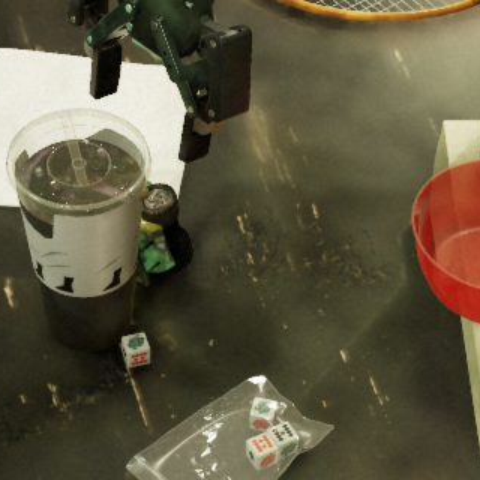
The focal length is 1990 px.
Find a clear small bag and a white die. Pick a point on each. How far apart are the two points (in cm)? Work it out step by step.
Clear small bag: at (260, 443), depth ≈ 127.5 cm
White die: at (131, 351), depth ≈ 132.4 cm
Offset in the image plane ≈ 10.4 cm
Depth offset = 132.4 − 127.5 = 4.9 cm
Distance = √(offset in the image plane² + depth offset²) = √(10.4² + 4.9²) = 11.5 cm
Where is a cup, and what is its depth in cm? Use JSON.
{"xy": [101, 258], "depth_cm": 126.5}
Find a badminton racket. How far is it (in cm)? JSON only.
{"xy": [416, 15], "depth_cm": 158.2}
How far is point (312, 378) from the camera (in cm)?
133.8
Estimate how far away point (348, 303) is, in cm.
138.6
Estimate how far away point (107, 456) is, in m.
1.285
